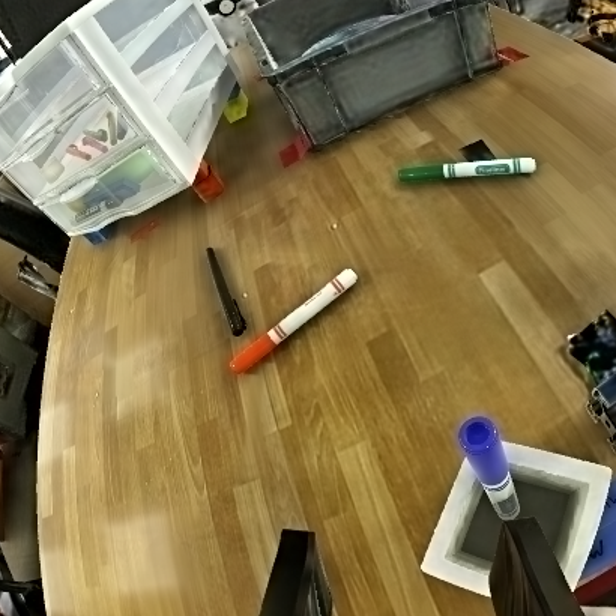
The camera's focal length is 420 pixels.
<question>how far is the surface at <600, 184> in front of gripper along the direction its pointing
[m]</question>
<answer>approx. 0.282m</answer>
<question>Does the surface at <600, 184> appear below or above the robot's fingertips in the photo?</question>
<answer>above</answer>
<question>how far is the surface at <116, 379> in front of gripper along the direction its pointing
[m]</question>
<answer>approx. 0.322m</answer>
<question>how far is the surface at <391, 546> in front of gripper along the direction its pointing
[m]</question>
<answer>approx. 0.143m</answer>
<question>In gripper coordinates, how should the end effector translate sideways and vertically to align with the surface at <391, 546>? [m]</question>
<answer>0.009m to the right, then 0.141m down</answer>
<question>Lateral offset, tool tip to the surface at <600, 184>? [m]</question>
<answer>0.213m to the right</answer>
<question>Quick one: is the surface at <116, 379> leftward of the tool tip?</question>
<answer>yes</answer>
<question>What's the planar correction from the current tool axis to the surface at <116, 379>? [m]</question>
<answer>0.290m to the left, then 0.105m down</answer>
